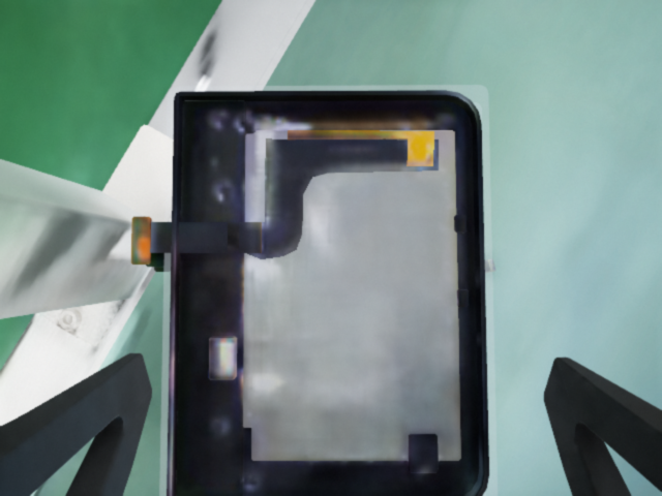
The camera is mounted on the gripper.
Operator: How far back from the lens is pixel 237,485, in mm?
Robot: 129 mm
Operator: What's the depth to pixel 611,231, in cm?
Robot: 26.4 cm
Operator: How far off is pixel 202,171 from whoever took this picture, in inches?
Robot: 5.3 in
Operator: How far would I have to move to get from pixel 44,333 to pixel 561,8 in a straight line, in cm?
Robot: 36.3 cm
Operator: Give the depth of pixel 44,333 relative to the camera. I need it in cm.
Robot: 26.3 cm
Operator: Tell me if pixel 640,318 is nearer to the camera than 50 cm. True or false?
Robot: true
